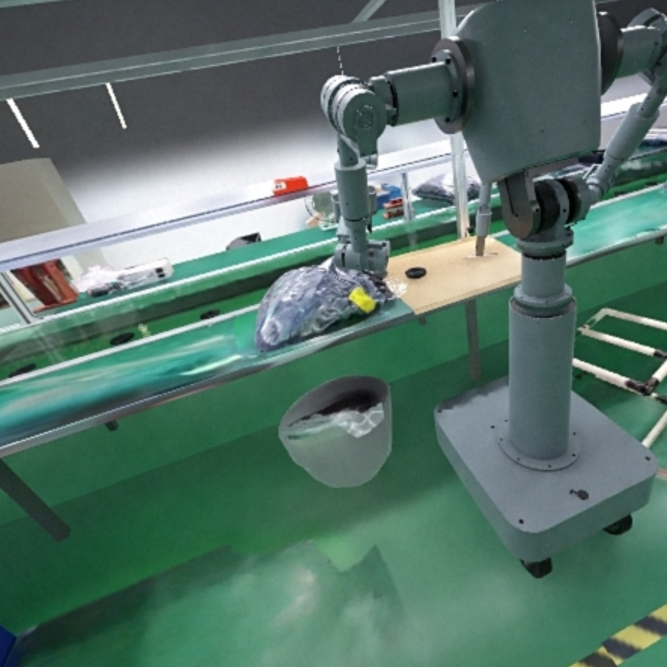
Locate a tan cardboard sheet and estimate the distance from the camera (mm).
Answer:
(452, 283), 1271 mm

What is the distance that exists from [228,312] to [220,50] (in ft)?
4.540

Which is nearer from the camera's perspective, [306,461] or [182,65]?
[306,461]

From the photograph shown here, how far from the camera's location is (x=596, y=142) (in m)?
0.655

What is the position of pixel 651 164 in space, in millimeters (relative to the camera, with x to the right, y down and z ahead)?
(2069, -1094, 2038)

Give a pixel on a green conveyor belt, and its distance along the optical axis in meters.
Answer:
(178,300), 1.860 meters

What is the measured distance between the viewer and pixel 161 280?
2.221m

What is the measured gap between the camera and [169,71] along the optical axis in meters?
2.092

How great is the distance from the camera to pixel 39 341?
71.40 inches

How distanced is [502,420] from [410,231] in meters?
1.182

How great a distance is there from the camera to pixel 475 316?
5.679 ft

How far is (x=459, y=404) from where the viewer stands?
1.338 meters

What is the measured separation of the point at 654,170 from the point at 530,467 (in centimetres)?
213.8

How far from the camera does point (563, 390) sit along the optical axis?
0.918m

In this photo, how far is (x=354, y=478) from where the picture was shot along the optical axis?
4.717 feet

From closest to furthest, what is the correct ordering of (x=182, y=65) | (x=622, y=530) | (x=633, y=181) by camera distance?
(x=622, y=530) < (x=633, y=181) < (x=182, y=65)

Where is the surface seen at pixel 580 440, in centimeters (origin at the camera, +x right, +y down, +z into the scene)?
(77.9, 33.3, 105.5)

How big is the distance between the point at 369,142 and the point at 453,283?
2.460 ft

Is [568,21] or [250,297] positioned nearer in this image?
[568,21]
